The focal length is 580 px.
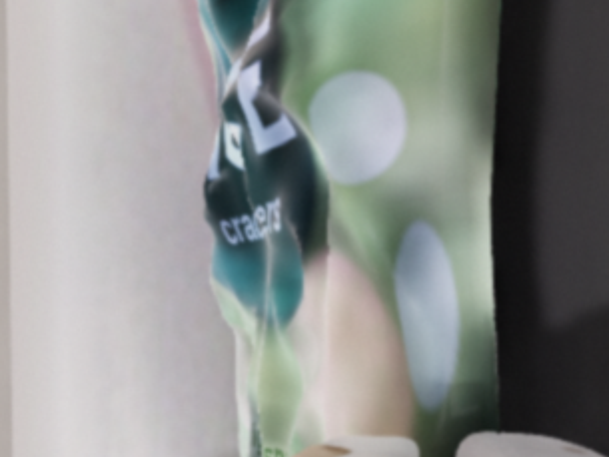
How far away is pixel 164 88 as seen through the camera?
301 mm

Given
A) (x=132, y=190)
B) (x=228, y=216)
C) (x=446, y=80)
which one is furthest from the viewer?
(x=132, y=190)

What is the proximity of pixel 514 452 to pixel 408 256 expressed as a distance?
30 mm

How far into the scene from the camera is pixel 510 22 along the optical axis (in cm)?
12.0

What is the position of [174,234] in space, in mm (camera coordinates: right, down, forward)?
(-65, 2, 298)

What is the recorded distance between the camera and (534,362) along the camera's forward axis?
12.3 cm

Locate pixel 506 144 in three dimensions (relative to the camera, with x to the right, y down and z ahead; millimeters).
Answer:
(45, -19, 124)

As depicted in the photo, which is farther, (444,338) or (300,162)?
(300,162)

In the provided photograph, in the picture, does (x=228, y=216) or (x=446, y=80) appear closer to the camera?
(x=446, y=80)

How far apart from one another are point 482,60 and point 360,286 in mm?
43

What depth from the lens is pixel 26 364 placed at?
72.4 cm

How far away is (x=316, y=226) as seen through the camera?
0.394ft

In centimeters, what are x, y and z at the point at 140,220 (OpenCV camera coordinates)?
(-9.4, -0.6, 34.3)

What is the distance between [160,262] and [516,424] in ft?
0.74

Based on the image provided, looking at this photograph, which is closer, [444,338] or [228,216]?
[444,338]

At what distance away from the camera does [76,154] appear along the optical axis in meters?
0.47

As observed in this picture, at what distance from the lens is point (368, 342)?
9.9 cm

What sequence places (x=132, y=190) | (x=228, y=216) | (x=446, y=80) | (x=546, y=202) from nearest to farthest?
(x=446, y=80) → (x=546, y=202) → (x=228, y=216) → (x=132, y=190)

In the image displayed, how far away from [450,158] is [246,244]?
9.7 centimetres

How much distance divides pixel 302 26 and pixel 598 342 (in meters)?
0.08

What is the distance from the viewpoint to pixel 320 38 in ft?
0.31

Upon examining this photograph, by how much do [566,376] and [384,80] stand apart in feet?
0.24

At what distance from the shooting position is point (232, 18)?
0.15 meters
